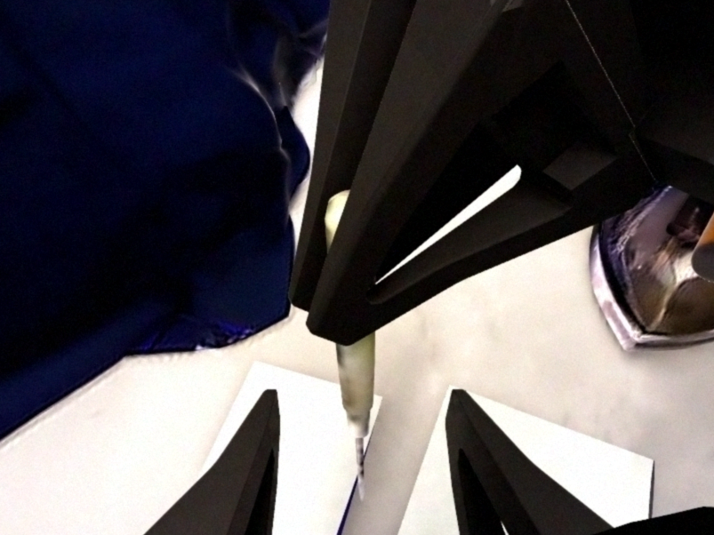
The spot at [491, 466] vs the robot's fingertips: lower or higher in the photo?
lower
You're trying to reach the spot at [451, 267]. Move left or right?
right
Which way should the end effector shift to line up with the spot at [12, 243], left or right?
left
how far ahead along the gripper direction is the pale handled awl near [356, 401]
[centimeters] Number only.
1.2
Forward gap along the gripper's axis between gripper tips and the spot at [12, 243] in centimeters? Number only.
19.1
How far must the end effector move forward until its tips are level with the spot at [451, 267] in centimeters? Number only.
1.1
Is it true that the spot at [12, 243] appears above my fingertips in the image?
yes
